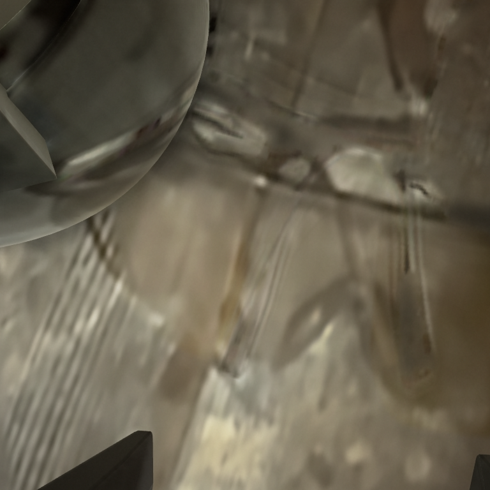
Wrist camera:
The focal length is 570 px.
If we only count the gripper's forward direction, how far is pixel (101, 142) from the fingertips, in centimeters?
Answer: 5.8 cm
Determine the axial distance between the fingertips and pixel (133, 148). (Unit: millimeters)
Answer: 73 mm
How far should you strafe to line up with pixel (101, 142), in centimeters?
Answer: Left 5.5 cm
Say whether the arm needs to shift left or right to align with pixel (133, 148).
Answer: Left
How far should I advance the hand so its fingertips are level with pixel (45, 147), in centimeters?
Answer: 3.7 cm
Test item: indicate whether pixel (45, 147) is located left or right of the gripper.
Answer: Left
